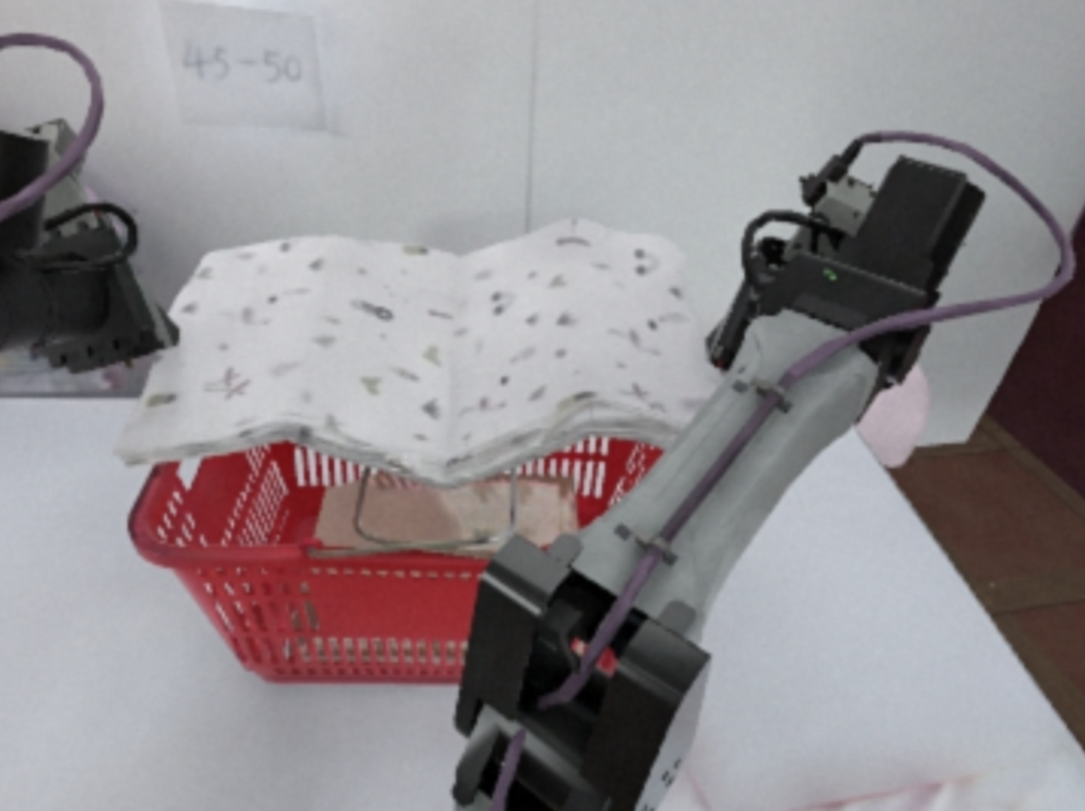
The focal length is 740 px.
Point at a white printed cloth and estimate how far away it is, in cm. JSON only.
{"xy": [551, 311], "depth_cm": 63.9}
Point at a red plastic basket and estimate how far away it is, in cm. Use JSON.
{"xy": [375, 618], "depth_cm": 65.6}
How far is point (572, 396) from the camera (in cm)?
54.9
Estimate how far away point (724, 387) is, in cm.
34.5
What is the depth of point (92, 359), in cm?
51.5
